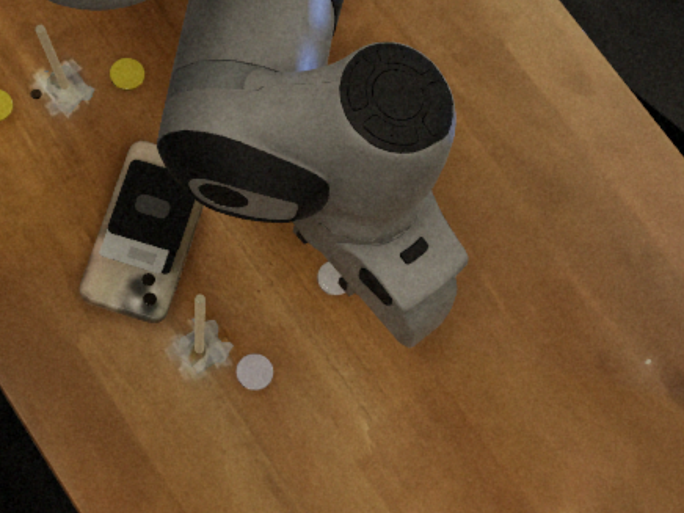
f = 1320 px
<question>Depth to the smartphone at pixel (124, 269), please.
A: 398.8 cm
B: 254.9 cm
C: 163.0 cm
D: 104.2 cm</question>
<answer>D</answer>
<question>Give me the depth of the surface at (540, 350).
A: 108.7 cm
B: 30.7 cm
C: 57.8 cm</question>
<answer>A</answer>
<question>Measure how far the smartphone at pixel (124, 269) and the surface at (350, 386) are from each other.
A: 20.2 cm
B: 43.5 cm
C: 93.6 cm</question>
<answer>A</answer>
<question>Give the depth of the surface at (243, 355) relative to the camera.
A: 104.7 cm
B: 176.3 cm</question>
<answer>A</answer>
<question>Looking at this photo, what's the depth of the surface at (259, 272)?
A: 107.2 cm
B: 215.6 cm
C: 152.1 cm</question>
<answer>A</answer>
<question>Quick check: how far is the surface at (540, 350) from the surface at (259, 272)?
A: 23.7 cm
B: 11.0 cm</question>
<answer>A</answer>
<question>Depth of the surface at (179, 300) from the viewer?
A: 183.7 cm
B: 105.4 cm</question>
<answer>B</answer>
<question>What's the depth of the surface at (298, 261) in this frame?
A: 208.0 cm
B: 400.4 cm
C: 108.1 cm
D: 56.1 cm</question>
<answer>C</answer>
